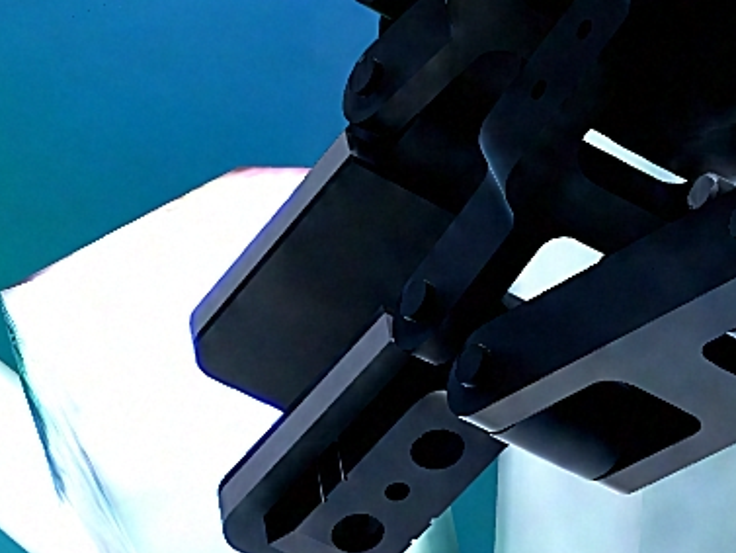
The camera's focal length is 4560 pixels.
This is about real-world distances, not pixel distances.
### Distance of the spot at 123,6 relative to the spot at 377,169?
Roughly 34.5 inches

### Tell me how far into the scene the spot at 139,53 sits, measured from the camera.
Roughly 55.1 inches

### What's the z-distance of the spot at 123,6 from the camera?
Roughly 56.8 inches

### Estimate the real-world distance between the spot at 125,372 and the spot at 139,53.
Roughly 20.3 inches

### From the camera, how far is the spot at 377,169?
Roughly 22.5 inches

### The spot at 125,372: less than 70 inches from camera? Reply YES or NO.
YES

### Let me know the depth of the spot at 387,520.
Roughly 21.7 inches

